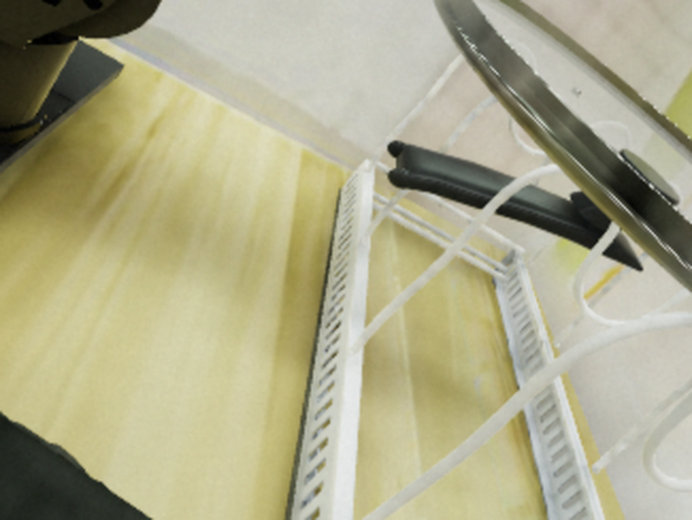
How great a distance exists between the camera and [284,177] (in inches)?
17.40

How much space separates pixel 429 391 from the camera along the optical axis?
0.37m

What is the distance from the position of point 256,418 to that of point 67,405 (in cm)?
7.6

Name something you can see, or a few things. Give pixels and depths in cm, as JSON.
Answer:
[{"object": "white wire dish rack", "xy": [550, 416], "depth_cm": 38.3}]

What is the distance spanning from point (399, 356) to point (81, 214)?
19.5 centimetres

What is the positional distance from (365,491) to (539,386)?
0.16 metres

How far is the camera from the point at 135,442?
266 mm

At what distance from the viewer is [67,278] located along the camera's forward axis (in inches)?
11.74

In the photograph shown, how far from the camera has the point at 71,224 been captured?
0.32 metres

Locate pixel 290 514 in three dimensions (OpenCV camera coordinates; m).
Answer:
(-0.013, 0.104, 0.273)

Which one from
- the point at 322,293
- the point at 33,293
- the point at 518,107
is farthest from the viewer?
the point at 322,293

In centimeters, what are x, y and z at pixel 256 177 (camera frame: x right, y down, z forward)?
(-5.2, -6.4, 42.3)

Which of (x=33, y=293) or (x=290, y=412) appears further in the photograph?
(x=290, y=412)

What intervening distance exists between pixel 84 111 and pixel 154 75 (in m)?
0.08

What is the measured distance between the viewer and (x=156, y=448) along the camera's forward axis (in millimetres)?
268

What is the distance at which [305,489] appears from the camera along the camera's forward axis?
27.0 cm

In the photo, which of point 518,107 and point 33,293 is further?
point 33,293

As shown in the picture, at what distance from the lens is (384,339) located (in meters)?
0.38
